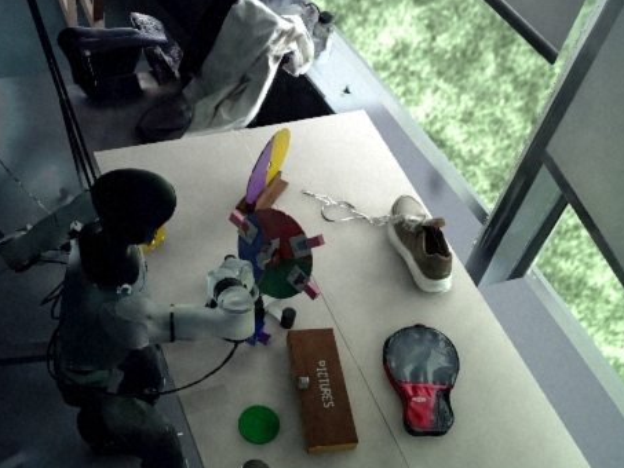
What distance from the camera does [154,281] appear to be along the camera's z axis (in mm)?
1865

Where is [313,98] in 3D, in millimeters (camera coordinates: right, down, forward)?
(5, -496, 2983)

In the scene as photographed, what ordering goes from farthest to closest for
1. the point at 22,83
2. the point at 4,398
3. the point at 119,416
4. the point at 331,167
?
1. the point at 22,83
2. the point at 4,398
3. the point at 331,167
4. the point at 119,416

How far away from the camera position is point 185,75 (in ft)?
8.997

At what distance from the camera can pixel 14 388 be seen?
2.460 metres

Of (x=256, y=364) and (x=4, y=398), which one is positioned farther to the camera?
(x=4, y=398)

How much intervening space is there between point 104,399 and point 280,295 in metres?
0.439

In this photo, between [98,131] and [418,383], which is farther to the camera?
[98,131]

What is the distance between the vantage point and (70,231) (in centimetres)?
160.2

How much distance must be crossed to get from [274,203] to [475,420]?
733 mm

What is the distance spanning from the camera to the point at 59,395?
8.108ft

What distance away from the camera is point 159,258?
190.9 centimetres

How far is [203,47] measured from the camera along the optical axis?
2678 millimetres

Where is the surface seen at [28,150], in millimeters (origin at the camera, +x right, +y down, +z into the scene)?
(-1065, -313, 3076)

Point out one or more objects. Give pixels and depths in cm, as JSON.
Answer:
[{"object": "brown shoe", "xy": [415, 238], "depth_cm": 198.5}, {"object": "jacket", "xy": [241, 70], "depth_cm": 248.8}, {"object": "case", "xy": [317, 410], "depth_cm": 168.4}]

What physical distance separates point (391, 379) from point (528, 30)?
0.853 m

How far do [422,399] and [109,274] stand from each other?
2.387 feet

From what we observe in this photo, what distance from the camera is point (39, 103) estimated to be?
10.639ft
